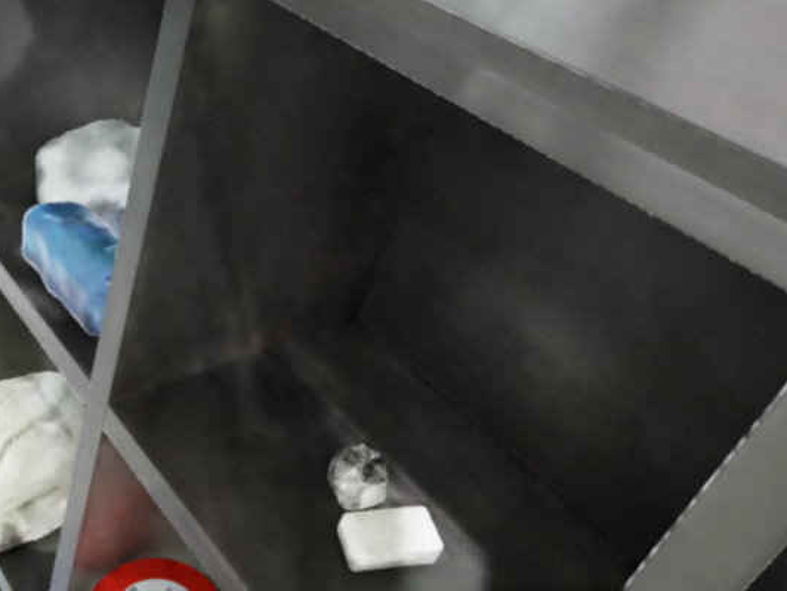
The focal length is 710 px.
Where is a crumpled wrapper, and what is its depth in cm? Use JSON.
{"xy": [349, 470], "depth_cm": 37.7}
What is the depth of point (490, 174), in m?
0.426
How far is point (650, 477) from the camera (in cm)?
38.6
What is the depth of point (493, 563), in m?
0.366
